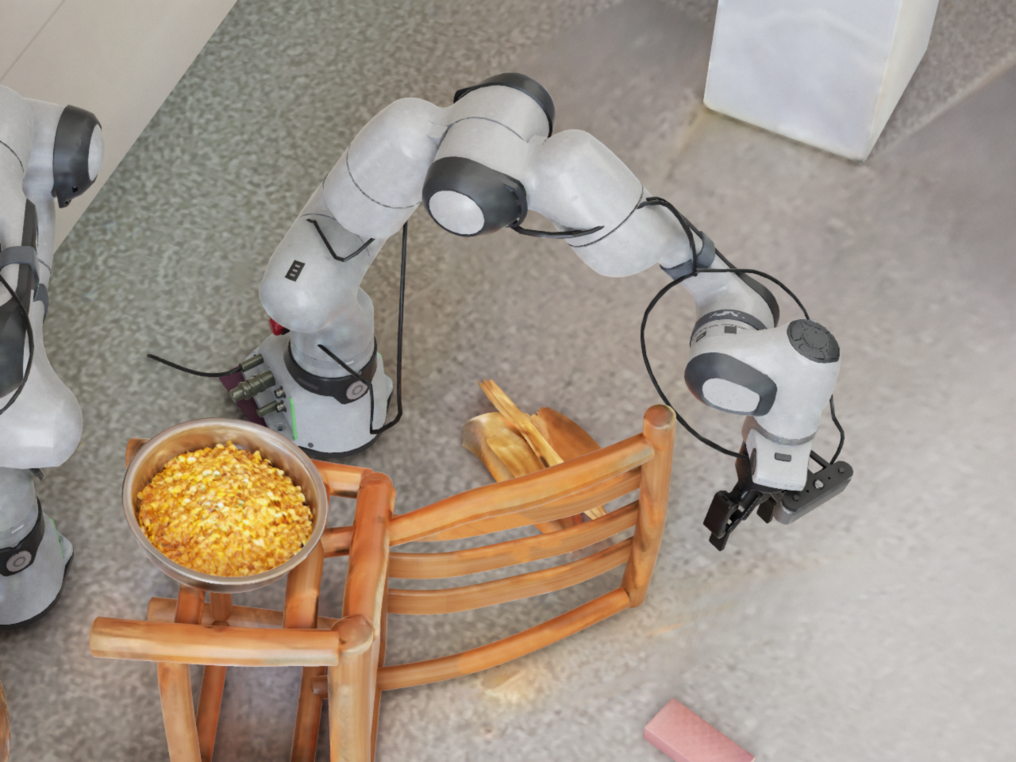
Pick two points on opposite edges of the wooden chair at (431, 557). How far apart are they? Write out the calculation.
Actual span ≈ 68.8 cm
Opposite edges: (162, 715), (675, 415)
Apparent span = √((675 − 162)² + (715 − 415)²) = 594 px
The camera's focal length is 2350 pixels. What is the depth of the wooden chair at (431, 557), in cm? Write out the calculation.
Depth = focal length × actual span / apparent span = 2350 × 68.8 / 594 = 272.2 cm
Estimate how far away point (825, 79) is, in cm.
350.9
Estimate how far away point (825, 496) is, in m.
2.89
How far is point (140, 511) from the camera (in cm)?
263.8
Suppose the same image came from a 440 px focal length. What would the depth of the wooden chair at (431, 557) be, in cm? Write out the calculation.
Depth = focal length × actual span / apparent span = 440 × 68.8 / 594 = 51.0 cm
